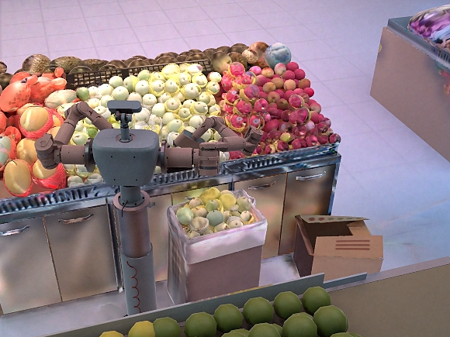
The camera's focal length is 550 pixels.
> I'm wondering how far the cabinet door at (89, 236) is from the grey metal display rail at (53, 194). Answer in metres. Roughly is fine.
0.4 m
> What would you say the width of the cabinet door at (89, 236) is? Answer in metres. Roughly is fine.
0.4 m
